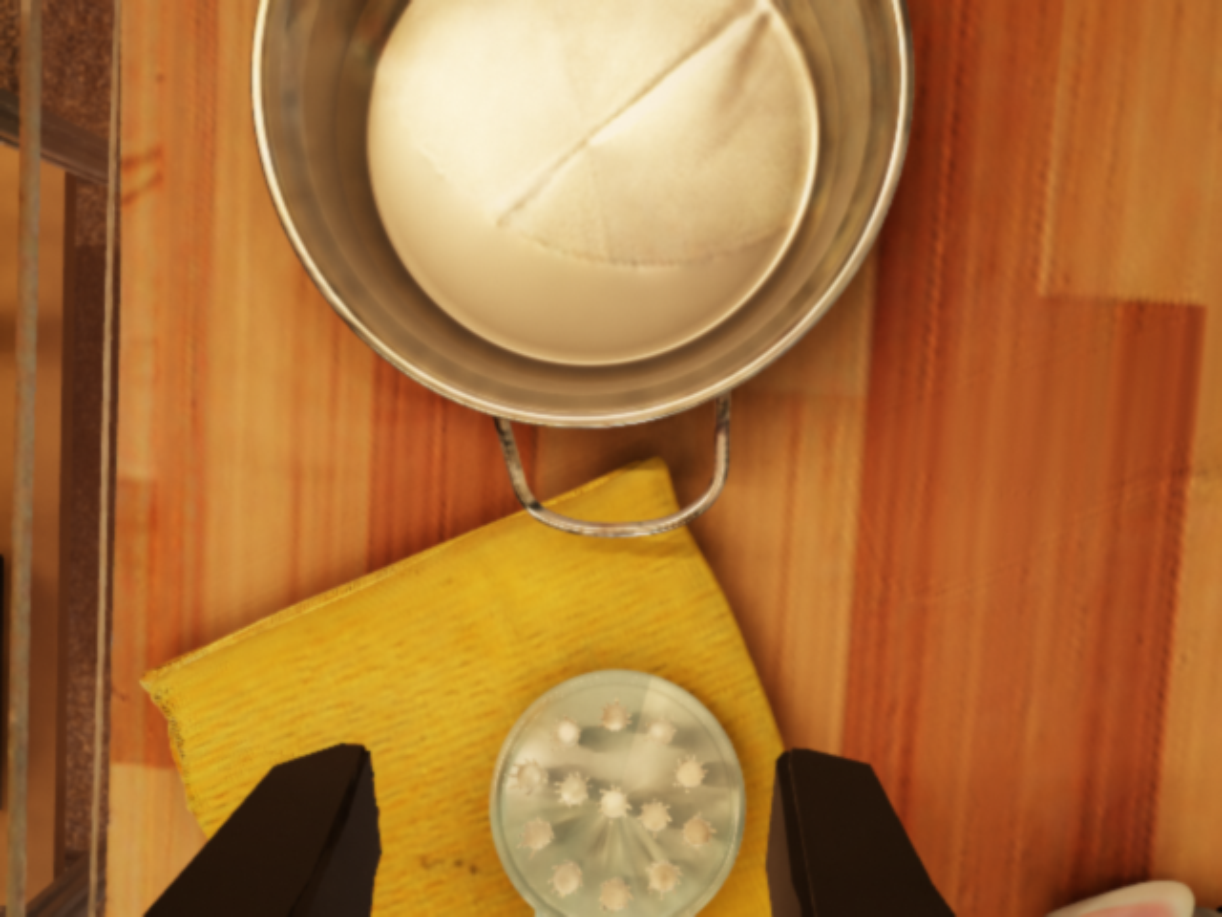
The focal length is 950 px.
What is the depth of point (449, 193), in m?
0.17
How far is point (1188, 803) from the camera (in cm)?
17.5
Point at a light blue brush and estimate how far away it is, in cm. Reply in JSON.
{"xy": [619, 830], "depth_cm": 15.0}
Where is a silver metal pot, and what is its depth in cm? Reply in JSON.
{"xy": [461, 195], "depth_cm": 16.8}
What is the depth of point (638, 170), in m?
0.17
